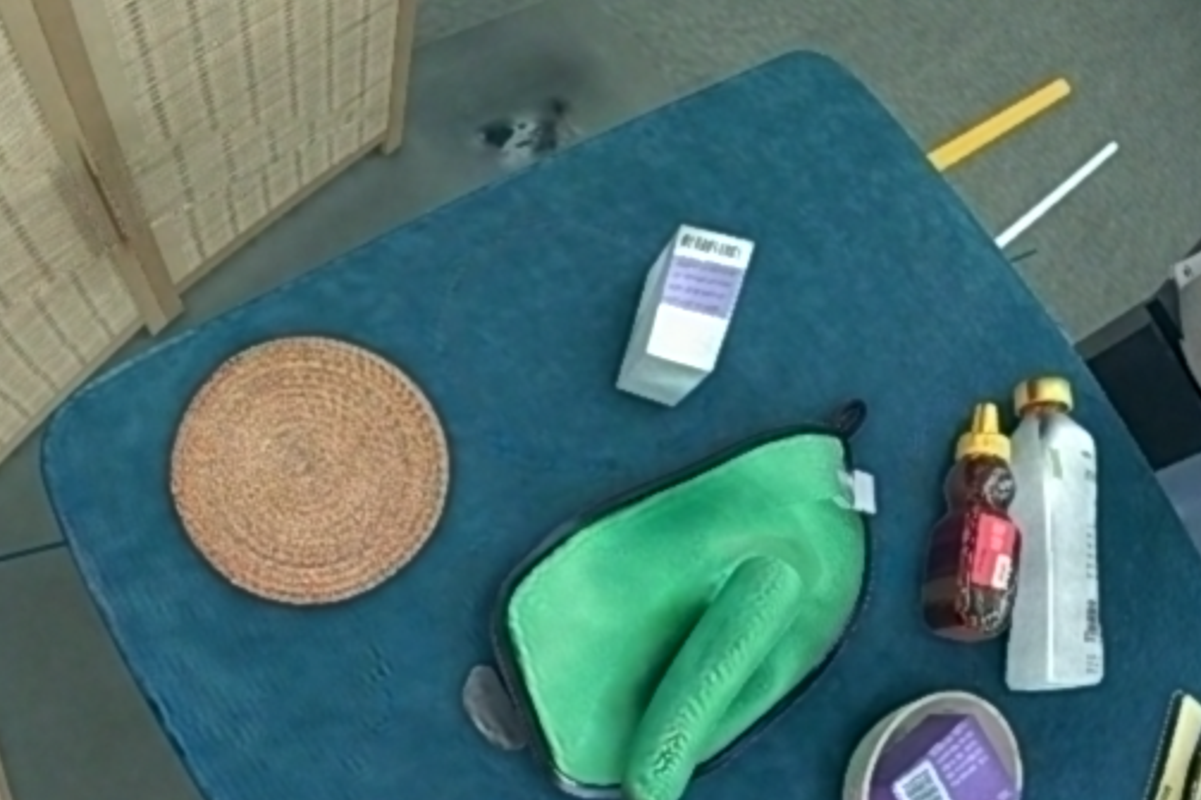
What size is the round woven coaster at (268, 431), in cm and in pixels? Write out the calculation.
Actual size ≈ 15.6 cm
Opposite edges: (212, 564), (403, 373)
Size in the image = √((403 - 212)² + (564 - 373)²) = 270 px
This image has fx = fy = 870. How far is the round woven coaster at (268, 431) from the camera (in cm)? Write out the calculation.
Distance from the camera = focal length × actual size / size in the image = 870 × 15.6 / 270 = 50.3 cm
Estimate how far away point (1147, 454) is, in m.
0.707
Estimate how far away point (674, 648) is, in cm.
45.7
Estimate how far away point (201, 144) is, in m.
1.014
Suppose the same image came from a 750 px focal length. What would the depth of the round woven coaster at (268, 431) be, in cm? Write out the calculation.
Distance from the camera = focal length × actual size / size in the image = 750 × 15.6 / 270 = 43.3 cm
